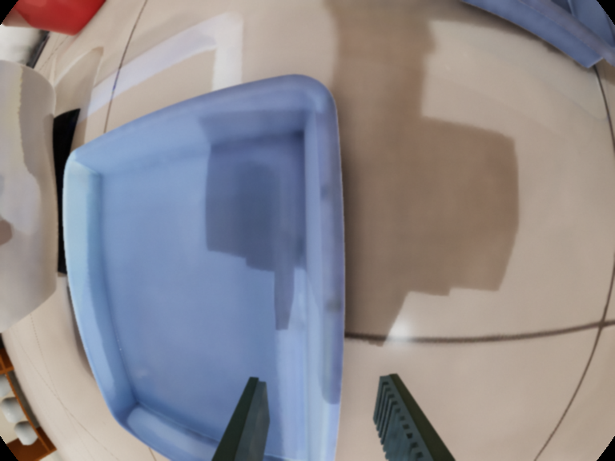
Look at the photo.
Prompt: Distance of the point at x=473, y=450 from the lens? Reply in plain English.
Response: The point at x=473, y=450 sits 10 cm from the camera.

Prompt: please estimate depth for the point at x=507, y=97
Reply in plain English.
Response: Measured from the camera, the point at x=507, y=97 is 9 cm away.

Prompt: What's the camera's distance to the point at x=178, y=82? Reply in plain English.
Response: The depth of the point at x=178, y=82 is 14 cm.

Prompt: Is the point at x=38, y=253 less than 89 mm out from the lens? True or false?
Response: False

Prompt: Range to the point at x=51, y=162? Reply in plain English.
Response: The point at x=51, y=162 appears at a camera distance of 16 cm.

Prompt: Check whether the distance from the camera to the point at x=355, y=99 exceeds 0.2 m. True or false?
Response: False

